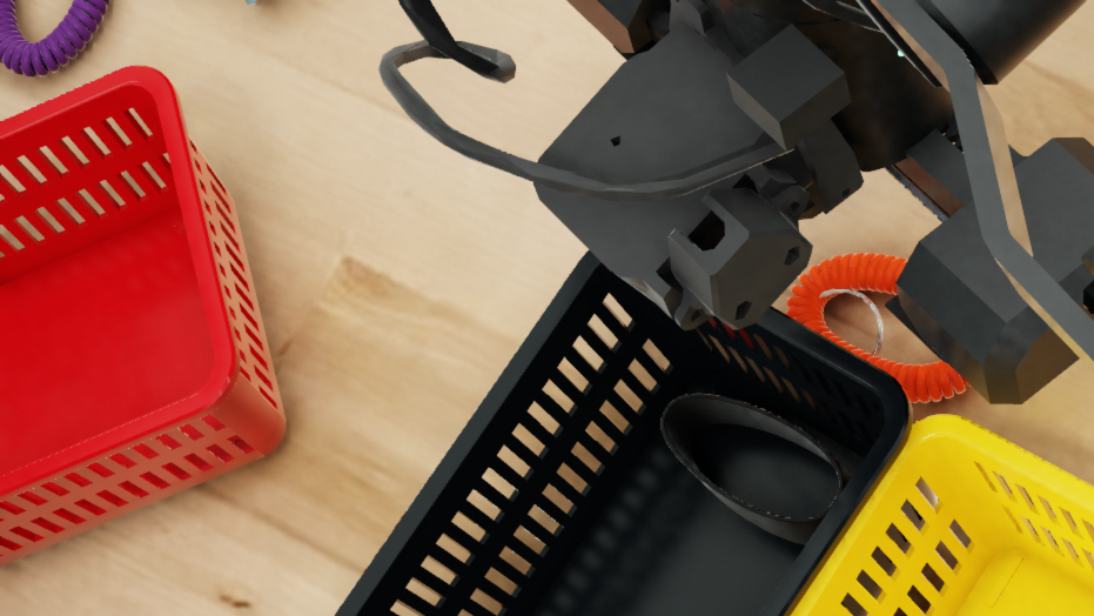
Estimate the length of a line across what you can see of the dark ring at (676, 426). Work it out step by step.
Physical size ≈ 2.8 cm
Edges: (720, 499), (777, 415)
Apparent size = √((777 − 720)² + (499 − 415)²) = 102 px
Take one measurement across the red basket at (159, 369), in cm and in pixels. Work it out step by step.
Physical size ≈ 11.9 cm
Edges: (49, 99), (146, 505)
Apparent size = √((146 − 49)² + (505 − 99)²) = 417 px
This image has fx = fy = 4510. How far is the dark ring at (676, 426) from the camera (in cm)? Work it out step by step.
Depth = focal length × physical size ÷ apparent size = 4510 × 2.8 ÷ 102 = 123.8 cm
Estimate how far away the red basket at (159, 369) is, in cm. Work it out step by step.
Depth = focal length × physical size ÷ apparent size = 4510 × 11.9 ÷ 417 = 128.7 cm
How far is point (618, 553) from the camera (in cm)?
124.4
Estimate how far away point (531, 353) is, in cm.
120.8
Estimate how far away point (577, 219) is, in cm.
111.1
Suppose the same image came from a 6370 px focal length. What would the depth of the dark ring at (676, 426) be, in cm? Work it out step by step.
Depth = focal length × physical size ÷ apparent size = 6370 × 2.8 ÷ 102 = 174.9 cm
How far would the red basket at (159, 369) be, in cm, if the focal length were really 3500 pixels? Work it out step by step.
Depth = focal length × physical size ÷ apparent size = 3500 × 11.9 ÷ 417 = 99.9 cm
